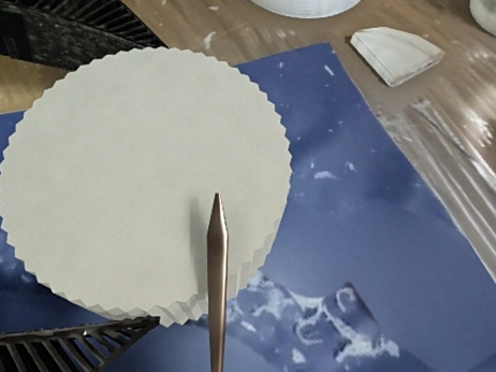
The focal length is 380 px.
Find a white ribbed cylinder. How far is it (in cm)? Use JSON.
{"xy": [89, 149], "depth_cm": 11.3}
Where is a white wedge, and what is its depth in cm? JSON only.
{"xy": [384, 44], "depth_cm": 20.7}
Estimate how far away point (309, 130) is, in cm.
18.4
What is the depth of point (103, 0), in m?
0.142
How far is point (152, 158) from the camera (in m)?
0.111
